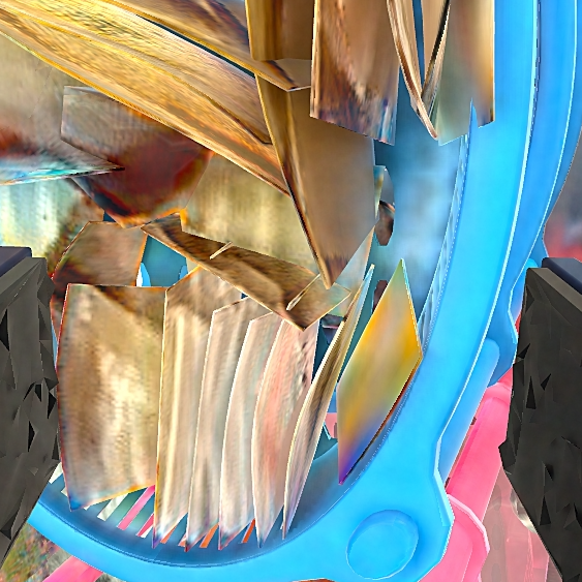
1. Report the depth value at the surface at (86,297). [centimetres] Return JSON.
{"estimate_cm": 22.3}
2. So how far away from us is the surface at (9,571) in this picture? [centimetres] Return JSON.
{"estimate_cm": 174.6}
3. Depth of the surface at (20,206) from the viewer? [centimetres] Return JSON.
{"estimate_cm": 24.8}
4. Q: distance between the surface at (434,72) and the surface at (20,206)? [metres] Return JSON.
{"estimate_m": 0.142}
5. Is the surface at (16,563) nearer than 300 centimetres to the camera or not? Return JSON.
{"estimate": true}
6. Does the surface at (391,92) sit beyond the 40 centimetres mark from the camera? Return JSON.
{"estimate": false}
